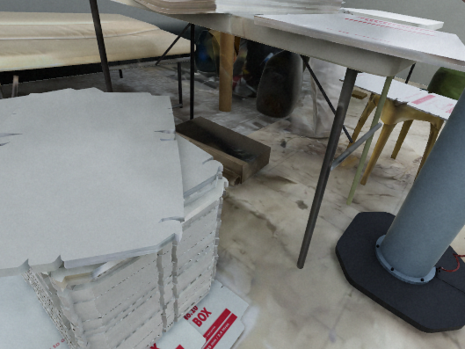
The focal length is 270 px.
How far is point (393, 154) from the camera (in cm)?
170.5
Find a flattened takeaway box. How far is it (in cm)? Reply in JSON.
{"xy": [207, 318], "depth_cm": 76.8}
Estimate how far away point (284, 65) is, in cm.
175.9
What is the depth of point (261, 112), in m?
2.01
